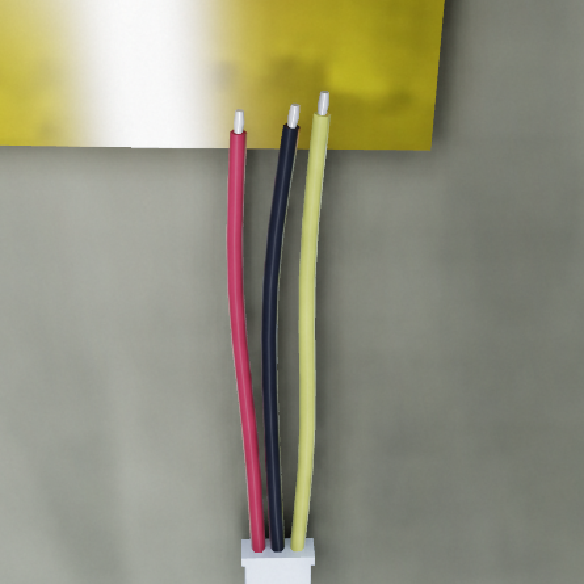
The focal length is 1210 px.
Point (353, 7) is it farther from camera than the wired plug at pixel (274, 558)? (Y/N) Answer: N.
What's the depth to point (550, 516)? (in centimetres) Digits only. Answer: 11.8
From the camera, how far is point (247, 486)? (in centimetres) Digits only. Answer: 11.1
Give an estimate of the distance between the wired plug at pixel (274, 558) and point (234, 495). (in centimetres) Digits only. Answer: 0.7
Estimate how far point (403, 583) lies from point (477, 583) in the physical scene. (in centimetres) Digits only. Answer: 0.7
How far into the scene is point (477, 583), counting from the camera? (in centimetres) Digits only. Answer: 12.1
